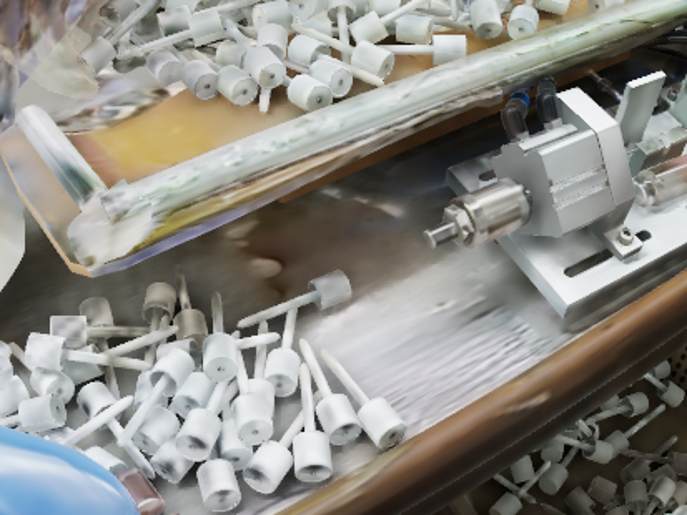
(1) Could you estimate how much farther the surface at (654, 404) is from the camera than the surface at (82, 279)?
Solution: 0.221 m
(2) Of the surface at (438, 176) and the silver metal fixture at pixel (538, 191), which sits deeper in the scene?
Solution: the surface at (438, 176)
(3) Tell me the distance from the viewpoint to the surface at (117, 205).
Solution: 0.420 m
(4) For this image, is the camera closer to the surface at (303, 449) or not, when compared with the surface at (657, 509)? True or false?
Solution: true
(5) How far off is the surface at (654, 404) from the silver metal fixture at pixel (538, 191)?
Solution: 0.395 m
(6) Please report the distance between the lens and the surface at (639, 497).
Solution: 0.662 m
